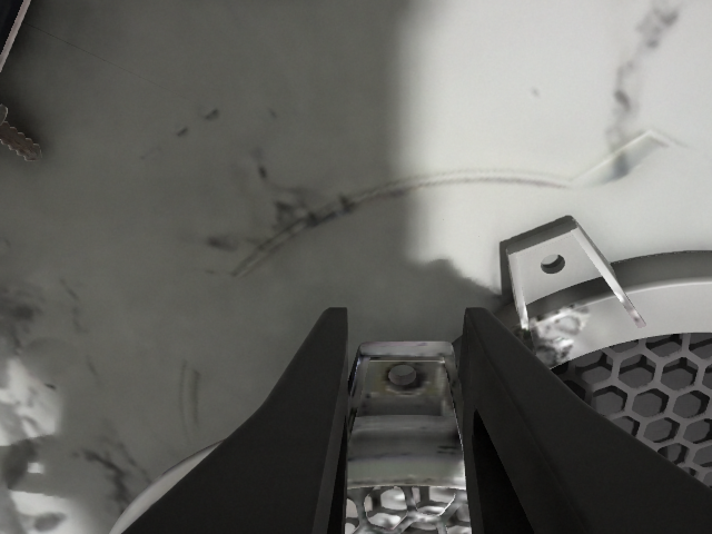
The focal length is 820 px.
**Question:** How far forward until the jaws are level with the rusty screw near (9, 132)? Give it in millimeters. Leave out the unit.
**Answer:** 26

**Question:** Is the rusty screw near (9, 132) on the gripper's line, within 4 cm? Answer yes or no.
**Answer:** no

